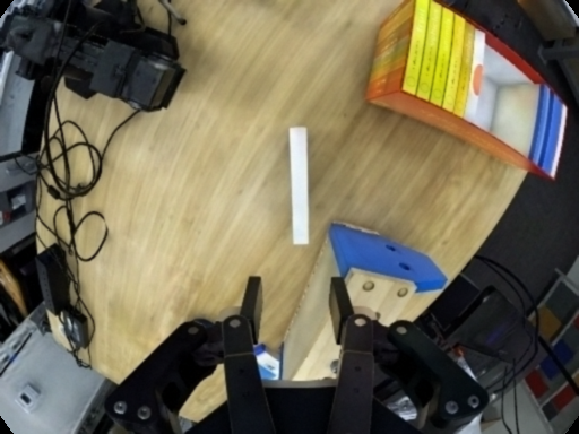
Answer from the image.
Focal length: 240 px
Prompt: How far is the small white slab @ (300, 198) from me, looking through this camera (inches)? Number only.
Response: 7.8

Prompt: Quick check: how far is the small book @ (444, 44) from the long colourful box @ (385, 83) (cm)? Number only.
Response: 7.0

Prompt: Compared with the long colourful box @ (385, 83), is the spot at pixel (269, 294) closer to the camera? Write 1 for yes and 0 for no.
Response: 0

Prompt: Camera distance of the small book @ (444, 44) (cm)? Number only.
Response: 13.9

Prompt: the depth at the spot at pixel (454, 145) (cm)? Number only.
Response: 26.0

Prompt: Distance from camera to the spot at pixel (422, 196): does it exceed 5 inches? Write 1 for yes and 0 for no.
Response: 1

